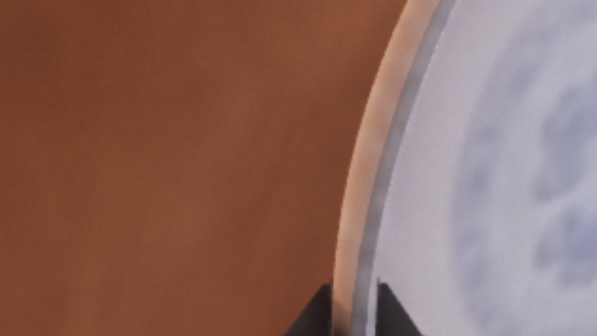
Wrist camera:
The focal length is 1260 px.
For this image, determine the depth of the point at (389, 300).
Approx. 20.8 centimeters
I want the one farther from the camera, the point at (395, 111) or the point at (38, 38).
The point at (38, 38)
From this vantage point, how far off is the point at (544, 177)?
Approx. 25.9 centimeters
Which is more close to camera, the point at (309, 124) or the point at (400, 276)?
The point at (400, 276)
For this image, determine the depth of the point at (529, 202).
Approx. 25.9 centimeters
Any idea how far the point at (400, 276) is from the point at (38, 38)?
Approx. 8.3 centimeters
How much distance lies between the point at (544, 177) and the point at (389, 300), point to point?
Approx. 6.6 centimeters
